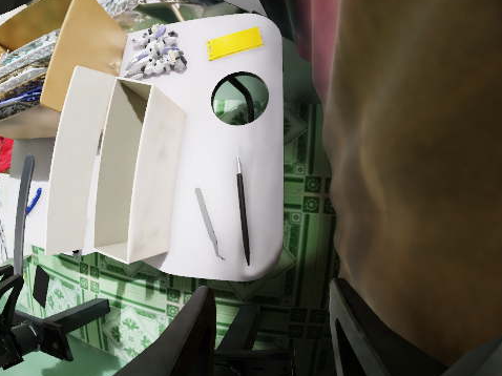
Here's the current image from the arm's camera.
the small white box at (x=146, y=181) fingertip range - 9.1 in.
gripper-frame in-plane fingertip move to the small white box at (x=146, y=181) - Left by 5.2 in / down by 2.0 in.
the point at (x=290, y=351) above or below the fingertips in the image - Below.
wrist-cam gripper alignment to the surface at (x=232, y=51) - Left by 1.8 in / up by 3.1 in.
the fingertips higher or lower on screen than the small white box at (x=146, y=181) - Lower.
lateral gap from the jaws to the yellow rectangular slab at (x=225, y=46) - Left by 2.3 in.
